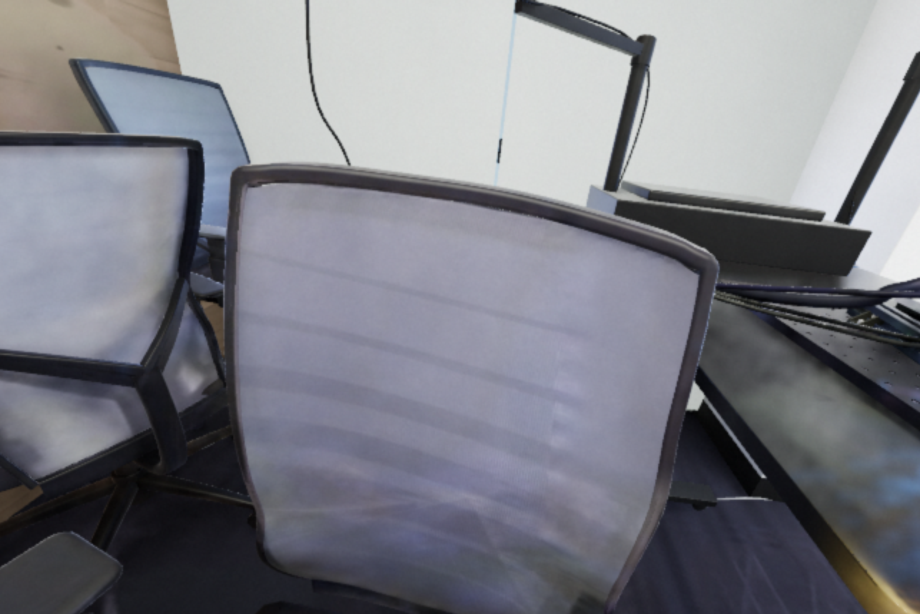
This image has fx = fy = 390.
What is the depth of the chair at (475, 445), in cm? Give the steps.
True span ≈ 43.5 cm
Edge pixels: (230, 422), (673, 465)
Span in the image = sqrt((673 - 230)^2 + (465 - 422)^2) = 445 px
Depth = focal length * true span / span in the image = 390 * 43.5 / 445 = 38.1 cm
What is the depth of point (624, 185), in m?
0.943
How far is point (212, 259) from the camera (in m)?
1.074
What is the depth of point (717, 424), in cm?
170.1
